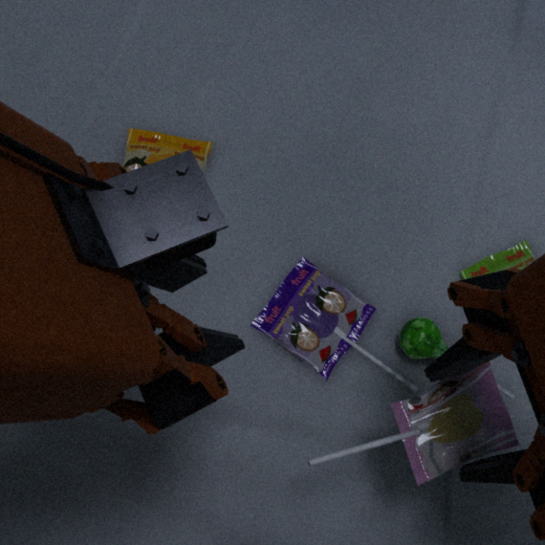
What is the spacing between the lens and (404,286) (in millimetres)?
472

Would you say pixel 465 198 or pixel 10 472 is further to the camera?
pixel 465 198

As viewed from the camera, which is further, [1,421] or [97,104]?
[97,104]

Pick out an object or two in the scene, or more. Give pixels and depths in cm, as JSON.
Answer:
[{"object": "green round lollipop", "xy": [425, 339], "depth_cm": 43.5}, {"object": "pink flat wrapped lollipop", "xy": [445, 440], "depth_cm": 36.0}, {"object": "purple flat wrapped lollipop", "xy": [318, 328], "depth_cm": 45.4}]

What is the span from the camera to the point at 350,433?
442 mm

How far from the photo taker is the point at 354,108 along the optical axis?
511mm

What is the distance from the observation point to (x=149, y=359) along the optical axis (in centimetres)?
20.2

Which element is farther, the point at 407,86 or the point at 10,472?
the point at 407,86

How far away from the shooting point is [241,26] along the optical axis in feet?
1.735

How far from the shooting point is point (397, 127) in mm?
508

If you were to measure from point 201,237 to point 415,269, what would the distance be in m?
0.292

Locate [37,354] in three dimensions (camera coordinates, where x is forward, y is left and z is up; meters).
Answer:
(0.151, 0.049, -0.017)

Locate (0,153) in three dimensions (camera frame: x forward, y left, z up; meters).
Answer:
(0.177, 0.066, 0.029)

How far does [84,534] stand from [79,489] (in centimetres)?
2.5

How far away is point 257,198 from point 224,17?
148 millimetres

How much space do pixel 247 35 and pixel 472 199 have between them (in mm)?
204

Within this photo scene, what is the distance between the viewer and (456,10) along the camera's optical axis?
1.773ft

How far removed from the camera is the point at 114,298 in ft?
0.639
